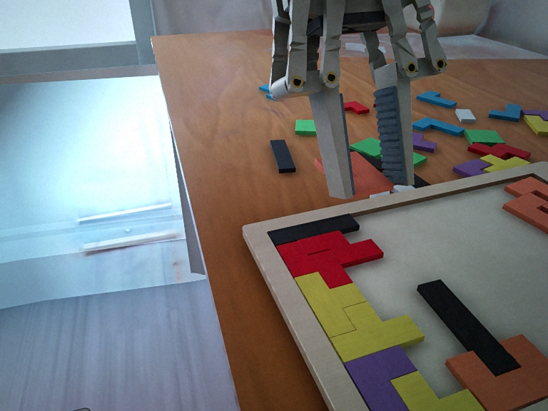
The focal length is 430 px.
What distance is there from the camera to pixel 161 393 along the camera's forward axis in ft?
3.302

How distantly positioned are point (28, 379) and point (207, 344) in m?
0.426

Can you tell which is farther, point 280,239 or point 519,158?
point 519,158

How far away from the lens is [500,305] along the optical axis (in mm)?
236

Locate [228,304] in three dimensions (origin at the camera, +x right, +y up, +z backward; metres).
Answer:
(-0.026, -0.056, -0.245)

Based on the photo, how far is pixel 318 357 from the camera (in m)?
0.204

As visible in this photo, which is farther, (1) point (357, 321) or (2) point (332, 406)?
(1) point (357, 321)

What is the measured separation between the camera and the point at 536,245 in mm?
279

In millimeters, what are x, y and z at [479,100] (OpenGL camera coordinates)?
(249, 127, -526)

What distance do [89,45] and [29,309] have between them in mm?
751

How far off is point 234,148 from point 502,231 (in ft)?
0.785

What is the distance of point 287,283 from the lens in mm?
244

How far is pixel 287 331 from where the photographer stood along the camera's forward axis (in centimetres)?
22.8

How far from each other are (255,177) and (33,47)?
2.889 ft

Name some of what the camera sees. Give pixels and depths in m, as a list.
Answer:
- purple block [376,365]: 0.200 m
- red zigzag block [330,271]: 0.251 m
- black bar block [449,308]: 0.228 m

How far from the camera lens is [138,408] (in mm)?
975

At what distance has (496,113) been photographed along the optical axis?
0.475m

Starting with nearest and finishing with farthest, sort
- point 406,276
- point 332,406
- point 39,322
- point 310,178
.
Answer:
point 332,406 → point 406,276 → point 310,178 → point 39,322
